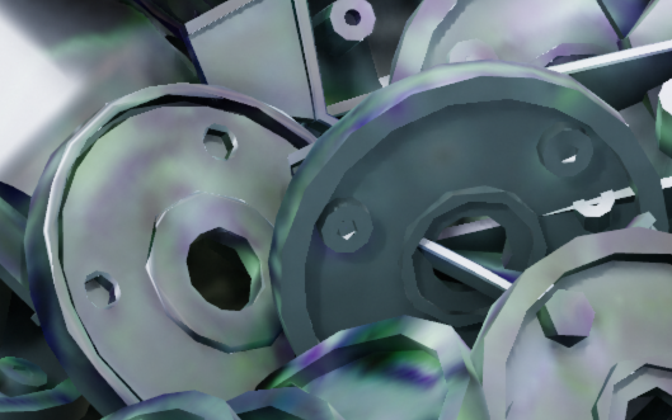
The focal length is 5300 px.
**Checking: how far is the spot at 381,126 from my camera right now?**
0.561 m

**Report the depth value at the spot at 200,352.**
0.568 m

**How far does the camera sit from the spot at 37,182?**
0.574 m

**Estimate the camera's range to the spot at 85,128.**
0.570 m

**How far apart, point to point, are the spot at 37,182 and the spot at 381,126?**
0.040 m

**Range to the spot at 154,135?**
0.576 m

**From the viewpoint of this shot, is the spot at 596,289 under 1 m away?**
yes

